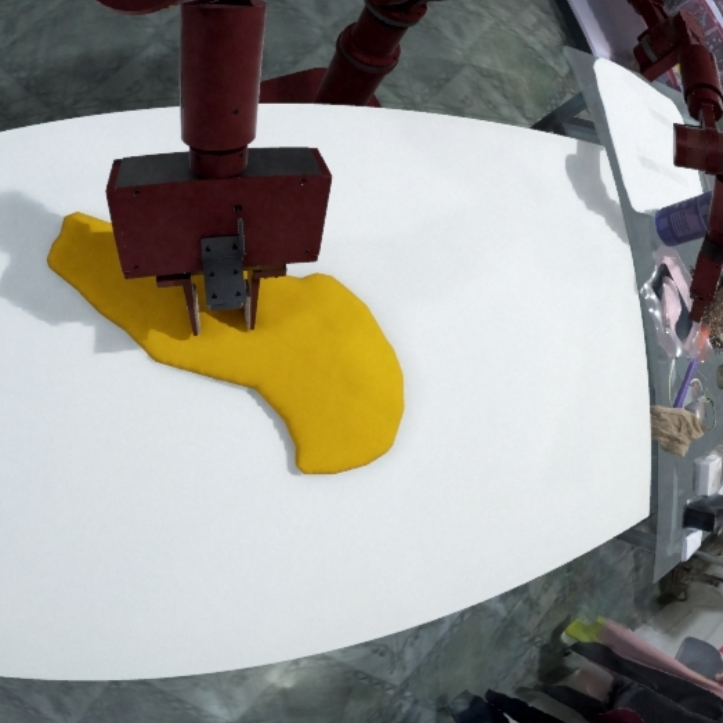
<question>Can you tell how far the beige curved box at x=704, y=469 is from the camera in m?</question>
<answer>About 0.711 m.</answer>
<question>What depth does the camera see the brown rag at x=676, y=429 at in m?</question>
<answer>About 0.667 m.</answer>
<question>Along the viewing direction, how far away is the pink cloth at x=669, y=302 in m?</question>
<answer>About 0.657 m.</answer>
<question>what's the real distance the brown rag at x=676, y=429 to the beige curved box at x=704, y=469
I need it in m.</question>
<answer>About 0.171 m.</answer>
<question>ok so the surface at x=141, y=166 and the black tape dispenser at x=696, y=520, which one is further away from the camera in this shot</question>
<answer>The black tape dispenser at x=696, y=520.</answer>
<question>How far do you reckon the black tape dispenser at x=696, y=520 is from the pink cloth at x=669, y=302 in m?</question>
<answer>About 0.458 m.</answer>
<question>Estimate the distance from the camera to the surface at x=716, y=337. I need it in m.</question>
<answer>About 0.710 m.</answer>
